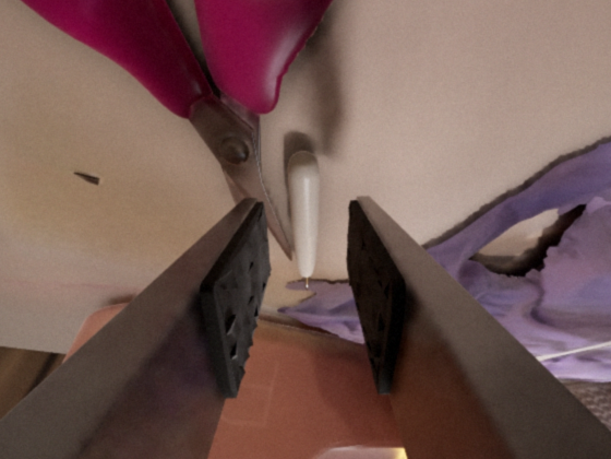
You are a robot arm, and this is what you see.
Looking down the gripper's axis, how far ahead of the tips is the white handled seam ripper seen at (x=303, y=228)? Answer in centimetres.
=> about 2.1 cm
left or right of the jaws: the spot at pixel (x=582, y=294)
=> right
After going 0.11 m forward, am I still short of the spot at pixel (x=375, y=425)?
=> no
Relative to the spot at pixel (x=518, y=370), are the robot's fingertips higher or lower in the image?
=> higher
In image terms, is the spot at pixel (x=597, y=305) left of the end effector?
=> no
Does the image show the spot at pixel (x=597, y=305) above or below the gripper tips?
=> below
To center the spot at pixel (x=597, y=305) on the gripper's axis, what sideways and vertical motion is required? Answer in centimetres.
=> 16.4 cm to the right / 6.3 cm down
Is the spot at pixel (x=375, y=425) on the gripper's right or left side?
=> right
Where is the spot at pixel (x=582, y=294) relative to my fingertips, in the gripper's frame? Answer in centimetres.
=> 14.7 cm to the right / 5.2 cm down / 3.9 cm forward
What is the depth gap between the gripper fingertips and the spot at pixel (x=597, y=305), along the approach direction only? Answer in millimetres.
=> about 43 mm
